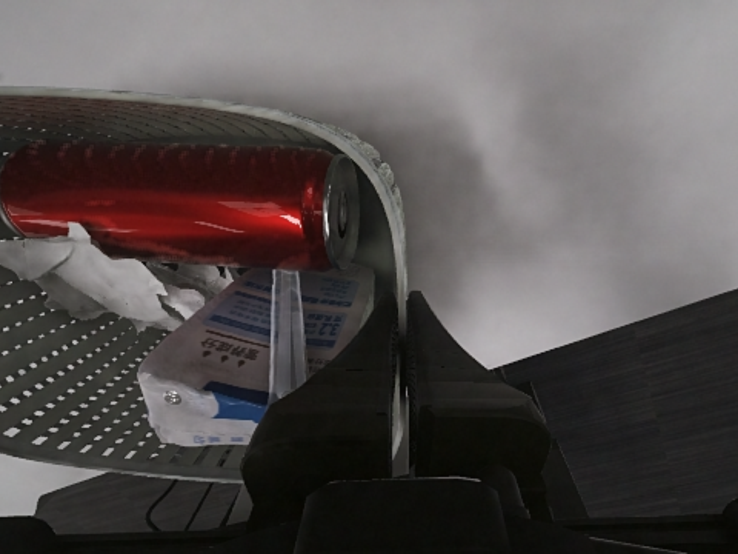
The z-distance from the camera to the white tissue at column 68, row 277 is 17.0 centimetres.
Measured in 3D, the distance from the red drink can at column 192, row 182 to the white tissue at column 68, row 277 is 7.9 centimetres.
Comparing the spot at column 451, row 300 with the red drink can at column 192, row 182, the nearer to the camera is the red drink can at column 192, row 182.
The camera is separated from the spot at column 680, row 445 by 108.6 centimetres.
